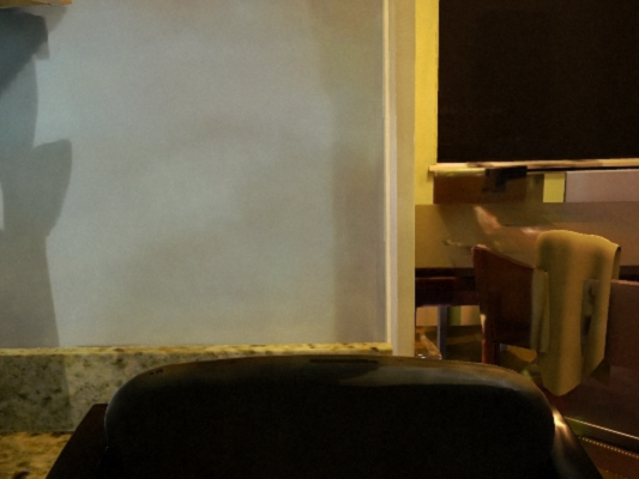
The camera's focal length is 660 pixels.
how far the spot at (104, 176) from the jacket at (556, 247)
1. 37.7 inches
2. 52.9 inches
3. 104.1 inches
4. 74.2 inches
1. 37.7 inches
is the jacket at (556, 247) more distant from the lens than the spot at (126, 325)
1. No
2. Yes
2. Yes
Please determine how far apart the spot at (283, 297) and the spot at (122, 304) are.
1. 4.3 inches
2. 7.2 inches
2. 7.2 inches
